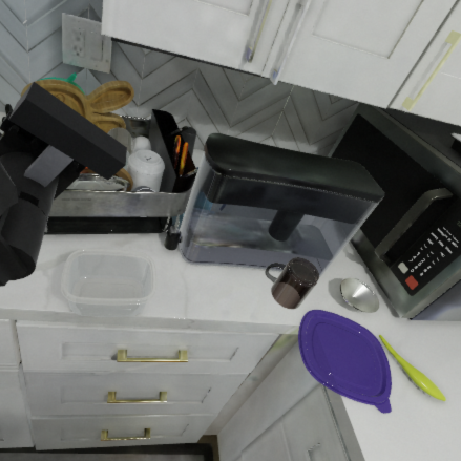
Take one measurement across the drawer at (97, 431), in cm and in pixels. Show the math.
Real size ≈ 52.3 cm
Edge pixels: (32, 432), (206, 430)
Apparent size = √((206 − 32)² + (432 − 430)²) = 174 px
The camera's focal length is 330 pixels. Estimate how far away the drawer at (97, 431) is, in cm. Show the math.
Depth = focal length × real size / apparent size = 330 × 52.3 / 174 = 99.2 cm
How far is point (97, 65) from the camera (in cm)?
90.1
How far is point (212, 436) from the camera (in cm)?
133.1
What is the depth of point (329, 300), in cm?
75.4
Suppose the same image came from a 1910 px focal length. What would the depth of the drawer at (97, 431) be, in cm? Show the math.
Depth = focal length × real size / apparent size = 1910 × 52.3 / 174 = 574.1 cm
